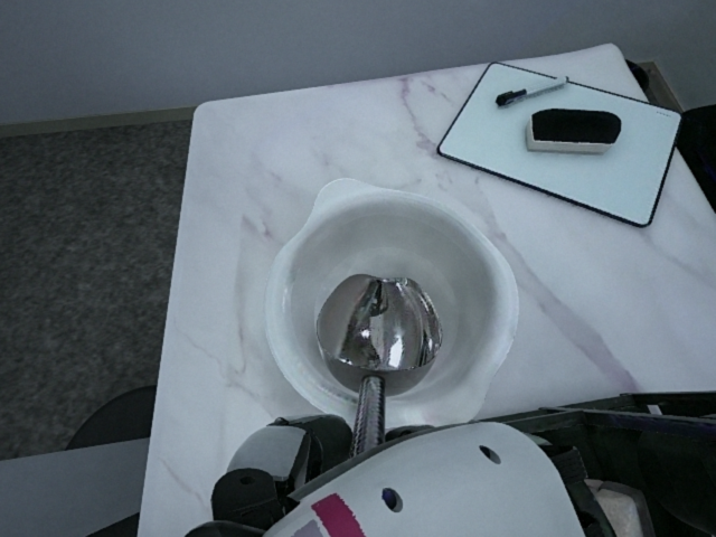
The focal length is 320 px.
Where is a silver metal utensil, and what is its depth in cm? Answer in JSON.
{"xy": [357, 338], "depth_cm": 31.4}
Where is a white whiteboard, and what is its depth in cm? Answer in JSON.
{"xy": [480, 147], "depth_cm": 47.7}
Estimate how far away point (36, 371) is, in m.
1.128
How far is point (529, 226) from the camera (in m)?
0.428
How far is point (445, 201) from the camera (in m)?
0.452
